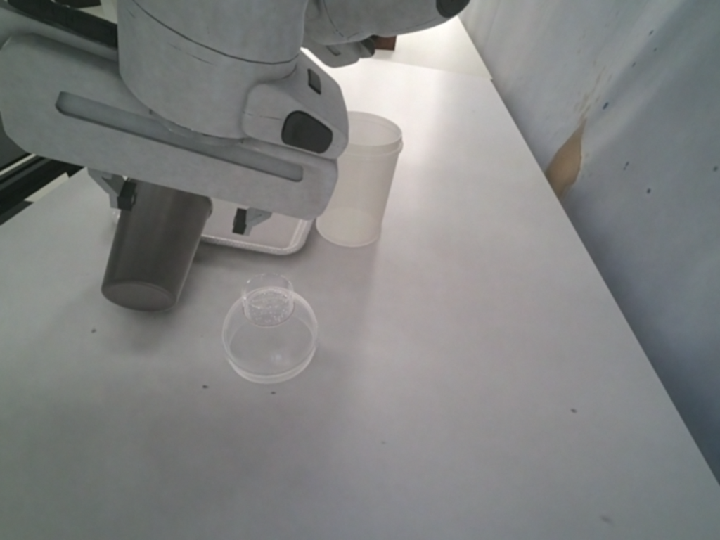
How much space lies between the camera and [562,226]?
1.823ft

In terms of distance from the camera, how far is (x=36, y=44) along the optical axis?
174 mm

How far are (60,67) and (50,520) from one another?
0.895 feet

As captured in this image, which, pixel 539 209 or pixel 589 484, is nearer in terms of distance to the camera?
pixel 589 484

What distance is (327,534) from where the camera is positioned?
23.8 centimetres

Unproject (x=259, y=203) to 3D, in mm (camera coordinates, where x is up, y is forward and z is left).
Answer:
(51, 271, 77)

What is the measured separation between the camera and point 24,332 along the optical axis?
317 millimetres

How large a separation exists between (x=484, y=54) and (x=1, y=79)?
176.0 cm

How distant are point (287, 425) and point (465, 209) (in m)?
0.419

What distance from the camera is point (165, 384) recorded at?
0.980 feet

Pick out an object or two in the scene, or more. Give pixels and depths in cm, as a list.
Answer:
- clear dome (261, 346): 28.3 cm

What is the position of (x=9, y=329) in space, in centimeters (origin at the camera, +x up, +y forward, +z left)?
(-5.4, 31.7, 31.7)

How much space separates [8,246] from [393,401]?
0.449m

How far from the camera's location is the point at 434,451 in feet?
0.938

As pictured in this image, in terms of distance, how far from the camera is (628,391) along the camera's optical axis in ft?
1.147

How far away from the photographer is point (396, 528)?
245mm

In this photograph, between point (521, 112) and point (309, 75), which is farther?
point (521, 112)

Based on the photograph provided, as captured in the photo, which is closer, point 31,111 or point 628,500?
point 31,111
